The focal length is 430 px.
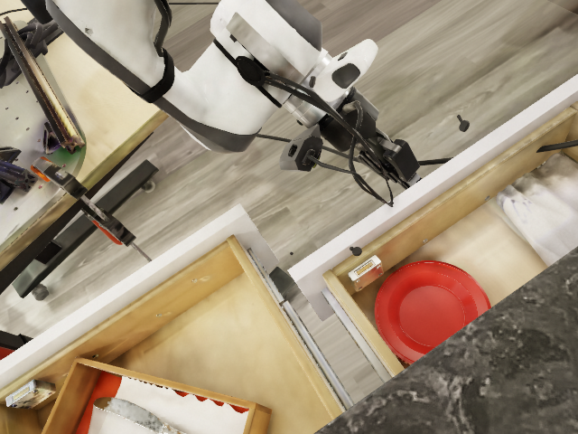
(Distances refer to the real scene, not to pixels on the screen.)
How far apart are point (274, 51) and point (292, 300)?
3.356ft

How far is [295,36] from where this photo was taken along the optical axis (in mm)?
415

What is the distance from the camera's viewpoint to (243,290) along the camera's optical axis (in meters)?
0.610

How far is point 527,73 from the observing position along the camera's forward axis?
1.545 metres

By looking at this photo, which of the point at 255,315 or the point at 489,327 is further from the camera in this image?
the point at 255,315

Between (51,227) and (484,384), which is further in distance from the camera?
(51,227)

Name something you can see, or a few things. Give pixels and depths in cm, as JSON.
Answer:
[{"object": "wooden box", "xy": [95, 379], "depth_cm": 58.3}, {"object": "table knife", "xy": [130, 410], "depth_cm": 55.0}]

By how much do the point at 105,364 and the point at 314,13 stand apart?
75.52 inches

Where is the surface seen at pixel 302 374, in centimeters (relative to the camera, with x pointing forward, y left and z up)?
(53.2, -1.6, -19.5)

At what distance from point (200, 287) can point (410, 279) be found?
281mm

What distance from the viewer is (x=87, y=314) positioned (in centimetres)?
53.7

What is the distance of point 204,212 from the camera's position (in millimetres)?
1610

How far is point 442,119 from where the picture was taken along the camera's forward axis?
1.542 metres

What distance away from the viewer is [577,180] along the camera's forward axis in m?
0.542

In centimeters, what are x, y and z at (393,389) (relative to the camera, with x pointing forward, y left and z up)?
(36.0, -8.7, -14.4)

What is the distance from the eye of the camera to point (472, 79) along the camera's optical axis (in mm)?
1597

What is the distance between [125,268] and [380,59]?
130.1 cm

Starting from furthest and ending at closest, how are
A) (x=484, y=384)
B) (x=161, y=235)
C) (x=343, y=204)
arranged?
1. (x=161, y=235)
2. (x=343, y=204)
3. (x=484, y=384)
